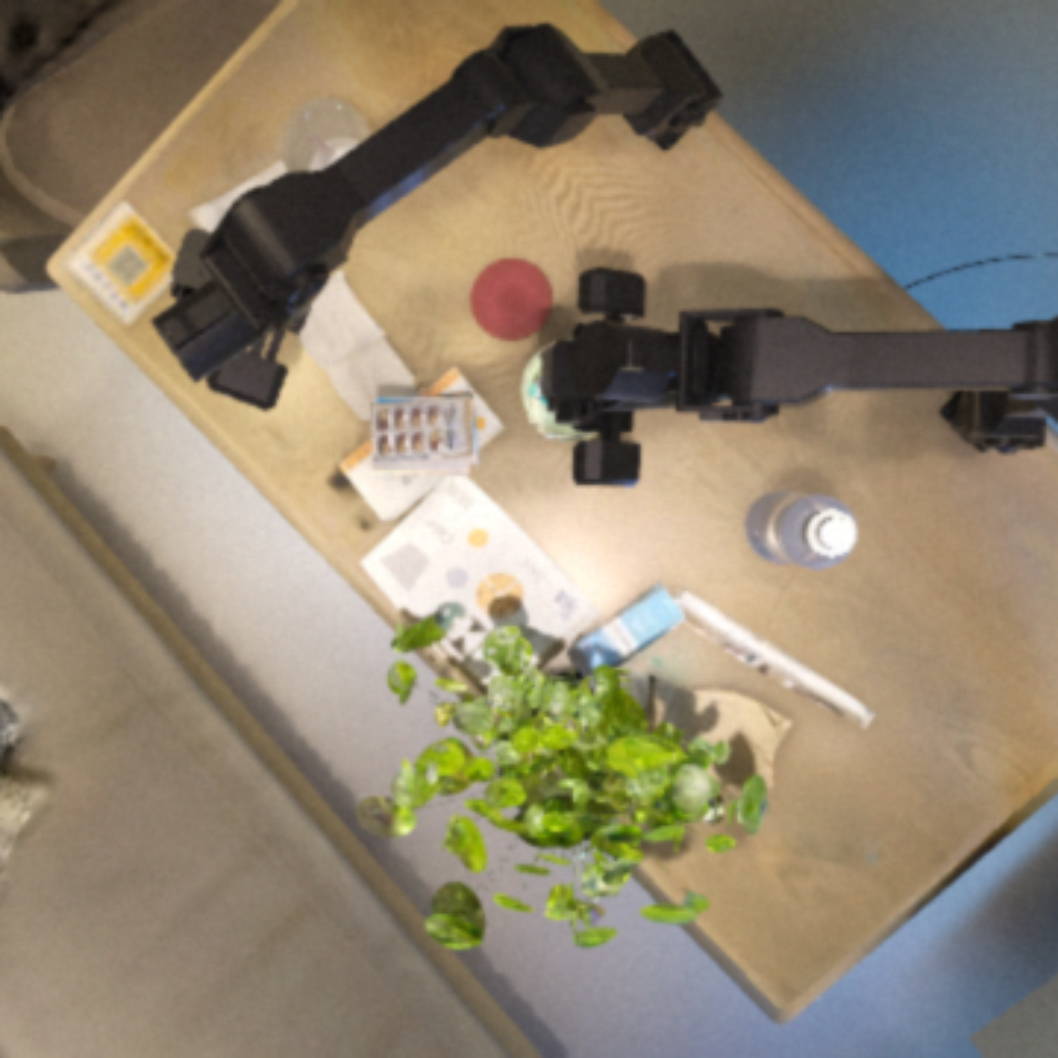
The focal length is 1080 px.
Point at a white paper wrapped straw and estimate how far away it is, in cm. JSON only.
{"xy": [709, 615], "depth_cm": 115.9}
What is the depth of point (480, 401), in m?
1.124
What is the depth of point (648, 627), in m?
1.126
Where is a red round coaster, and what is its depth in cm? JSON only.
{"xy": [509, 301], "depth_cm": 116.6}
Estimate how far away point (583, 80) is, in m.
0.804
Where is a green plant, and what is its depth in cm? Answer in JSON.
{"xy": [551, 742], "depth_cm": 96.7}
